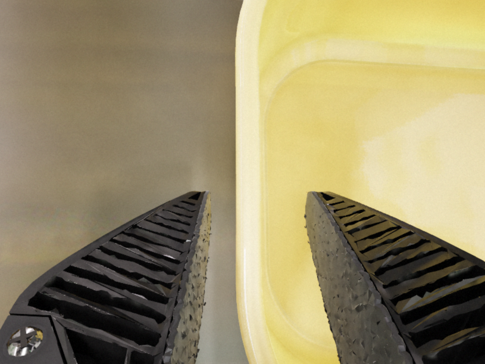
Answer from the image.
To center the spot at pixel (440,31) on the tool axis, the gripper moves 9 cm right and 3 cm up.
In the photo, the spot at pixel (468,111) is found to the right of the gripper.
From the end effector fingertips to the spot at pixel (9,179) it is 11 cm.
